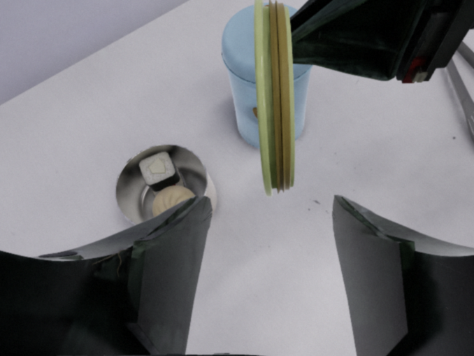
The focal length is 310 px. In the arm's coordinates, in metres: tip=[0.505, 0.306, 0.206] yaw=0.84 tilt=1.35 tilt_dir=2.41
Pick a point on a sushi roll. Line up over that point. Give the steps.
Sushi roll: pixel (156, 175)
Going straight down, the gripper lands at: (273, 271)
Offset right in the image ≈ -0.149 m
Offset up in the image ≈ 0.116 m
Image right, in the arm's axes = (cos(yaw), sin(yaw)) = (cos(0.84), sin(0.84)) = (0.667, 0.745)
Image up, in the arm's axes = (-sin(yaw), cos(yaw)) = (-0.745, 0.667)
Move = offset right × image right + offset up × image up = -0.149 × (0.667, 0.745) + 0.116 × (-0.745, 0.667) = (-0.186, -0.034) m
Target = tip + move = (0.505, 0.306) + (-0.186, -0.034) = (0.319, 0.272) m
Length of the move = √((-0.186)² + (-0.034)²) = 0.189 m
Lined up before the move (within 0.02 m)? 0.189 ≥ 0.02, so no
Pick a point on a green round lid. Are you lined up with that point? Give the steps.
Green round lid: pixel (275, 81)
Going straight down, the gripper lands at: (273, 271)
Offset right in the image ≈ 0.004 m
Offset up in the image ≈ 0.042 m
Image right, in the arm's axes = (cos(yaw), sin(yaw)) = (cos(0.84), sin(0.84)) = (0.667, 0.745)
Image up, in the arm's axes = (-sin(yaw), cos(yaw)) = (-0.745, 0.667)
Move = offset right × image right + offset up × image up = 0.004 × (0.667, 0.745) + 0.042 × (-0.745, 0.667) = (-0.029, 0.031) m
Target = tip + move = (0.505, 0.306) + (-0.029, 0.031) = (0.476, 0.337) m
Length of the move = √((-0.029)² + 0.031²) = 0.042 m
Lined up (within 0.02 m)? 0.042 ≥ 0.02, so no
